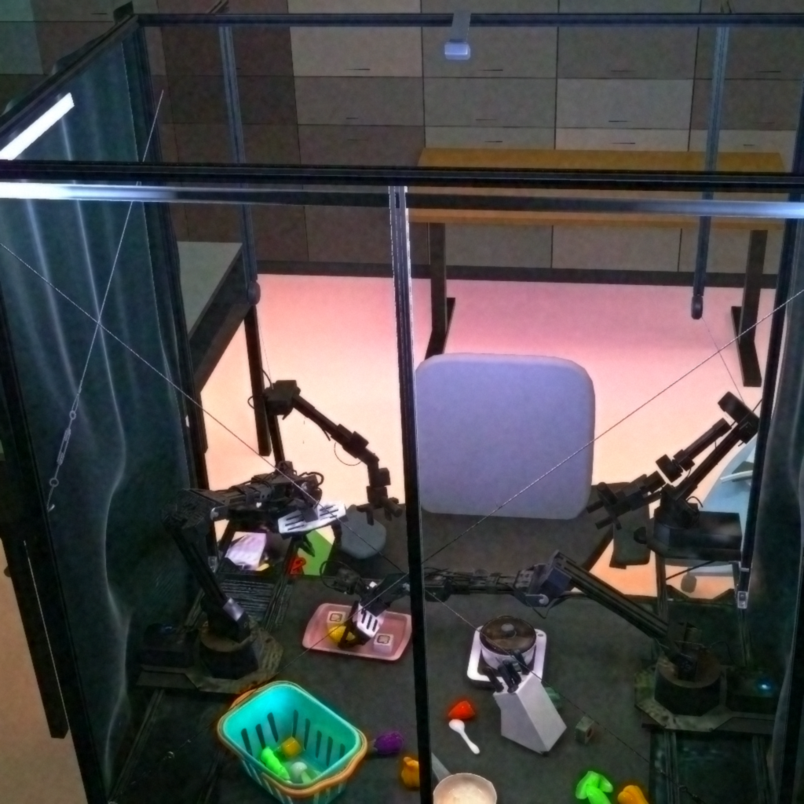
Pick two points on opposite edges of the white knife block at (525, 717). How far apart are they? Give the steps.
True size ≈ 13.4 cm
Edges: (511, 692), (545, 751)
Apparent size = √((545 - 511)² + (751 - 692)²) = 68 px
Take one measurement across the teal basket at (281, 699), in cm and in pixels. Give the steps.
True size ≈ 18.6 cm
Edges: (259, 784), (320, 702)
Apparent size = √((320 - 259)² + (784 - 702)²) = 102 px
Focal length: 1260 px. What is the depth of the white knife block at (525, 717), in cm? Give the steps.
Depth = focal length × true size / apparent size = 1260 × 13.4 / 68 = 248.3 cm
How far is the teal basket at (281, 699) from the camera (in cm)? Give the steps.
Depth = focal length × true size / apparent size = 1260 × 18.6 / 102 = 229.8 cm
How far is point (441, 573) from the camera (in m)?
2.550
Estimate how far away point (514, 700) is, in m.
2.415
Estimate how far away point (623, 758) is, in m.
2.425
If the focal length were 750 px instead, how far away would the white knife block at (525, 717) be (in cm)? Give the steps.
Depth = focal length × true size / apparent size = 750 × 13.4 / 68 = 147.8 cm
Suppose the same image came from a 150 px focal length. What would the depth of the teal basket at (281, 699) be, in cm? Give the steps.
Depth = focal length × true size / apparent size = 150 × 18.6 / 102 = 27.4 cm
